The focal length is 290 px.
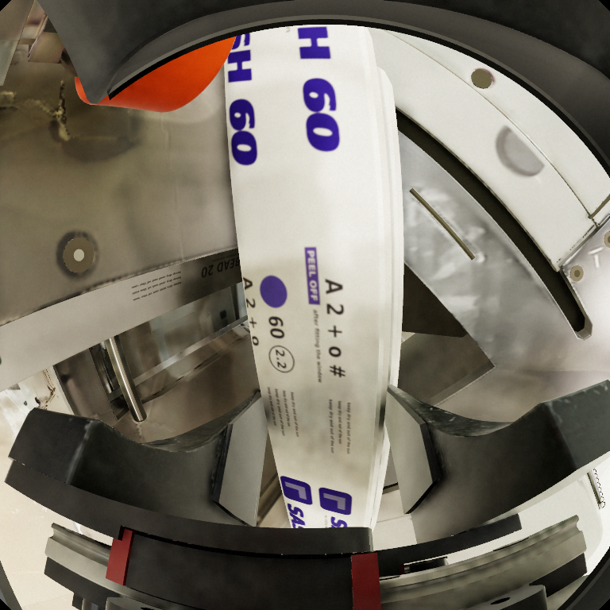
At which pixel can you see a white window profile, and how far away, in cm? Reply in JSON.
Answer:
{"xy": [308, 293], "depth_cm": 10.5}

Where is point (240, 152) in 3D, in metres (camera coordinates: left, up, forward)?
(0.024, 0.057, 0.097)

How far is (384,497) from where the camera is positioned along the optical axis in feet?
0.725

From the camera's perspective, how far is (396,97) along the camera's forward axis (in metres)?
0.126

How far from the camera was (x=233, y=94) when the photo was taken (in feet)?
0.293

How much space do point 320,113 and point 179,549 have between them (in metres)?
0.109

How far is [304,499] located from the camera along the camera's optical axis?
0.505ft

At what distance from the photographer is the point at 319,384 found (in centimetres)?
11.7

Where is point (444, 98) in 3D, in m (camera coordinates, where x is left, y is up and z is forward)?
(-0.074, 0.109, 0.115)

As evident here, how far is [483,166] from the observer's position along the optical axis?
11.9 cm

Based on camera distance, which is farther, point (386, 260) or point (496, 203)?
point (496, 203)

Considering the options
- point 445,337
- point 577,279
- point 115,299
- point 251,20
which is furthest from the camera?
point 445,337

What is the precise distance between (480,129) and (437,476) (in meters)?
0.156

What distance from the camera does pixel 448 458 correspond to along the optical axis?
6.4cm

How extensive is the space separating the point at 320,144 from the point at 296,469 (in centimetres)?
15.6

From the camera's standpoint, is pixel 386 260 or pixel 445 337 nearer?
pixel 386 260

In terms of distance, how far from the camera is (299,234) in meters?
0.099

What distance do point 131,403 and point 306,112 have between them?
0.846 feet
